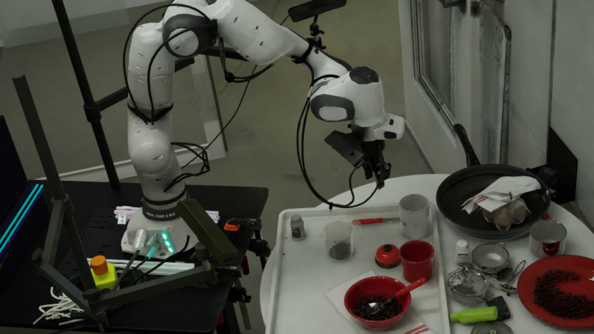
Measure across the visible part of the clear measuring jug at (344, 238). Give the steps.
Physical size ≈ 9.9 cm
Opposite edges: (336, 220), (352, 254)
Size in pixels = sqrt((352 - 336)^2 + (254 - 220)^2) = 38 px
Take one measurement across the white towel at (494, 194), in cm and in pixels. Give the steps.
Physical size ≈ 20.5 cm
Opposite edges: (465, 209), (531, 177)
Size in pixels = sqrt((531 - 465)^2 + (209 - 177)^2) = 73 px
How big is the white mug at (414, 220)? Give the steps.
Physical size ≈ 12.4 cm
Opposite edges: (414, 194), (415, 239)
Size in pixels = sqrt((415 - 414)^2 + (239 - 194)^2) = 45 px
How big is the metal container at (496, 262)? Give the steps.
Physical size ≈ 9.6 cm
Opposite edges: (472, 260), (509, 256)
Size in pixels = sqrt((509 - 472)^2 + (260 - 256)^2) = 37 px
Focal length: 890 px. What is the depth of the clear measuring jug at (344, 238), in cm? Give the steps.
Distance from the camera = focal length * physical size / size in pixels = 890 * 9.9 / 38 = 231.9 cm
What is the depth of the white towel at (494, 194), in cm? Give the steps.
Distance from the camera = focal length * physical size / size in pixels = 890 * 20.5 / 73 = 249.9 cm
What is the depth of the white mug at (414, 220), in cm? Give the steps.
Distance from the camera = focal length * physical size / size in pixels = 890 * 12.4 / 45 = 245.2 cm
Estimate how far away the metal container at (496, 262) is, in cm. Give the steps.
Distance from the camera = focal length * physical size / size in pixels = 890 * 9.6 / 37 = 230.9 cm
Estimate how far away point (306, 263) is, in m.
2.428
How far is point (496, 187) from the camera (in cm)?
248.6
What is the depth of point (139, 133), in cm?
217.1
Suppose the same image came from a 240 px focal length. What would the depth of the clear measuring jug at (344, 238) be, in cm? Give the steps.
Distance from the camera = focal length * physical size / size in pixels = 240 * 9.9 / 38 = 62.5 cm
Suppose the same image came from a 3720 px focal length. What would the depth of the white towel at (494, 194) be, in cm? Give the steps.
Distance from the camera = focal length * physical size / size in pixels = 3720 * 20.5 / 73 = 1044.7 cm
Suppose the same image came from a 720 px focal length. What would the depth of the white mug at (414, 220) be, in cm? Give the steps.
Distance from the camera = focal length * physical size / size in pixels = 720 * 12.4 / 45 = 198.4 cm
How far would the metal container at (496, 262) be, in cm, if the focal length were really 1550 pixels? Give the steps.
Distance from the camera = focal length * physical size / size in pixels = 1550 * 9.6 / 37 = 402.2 cm
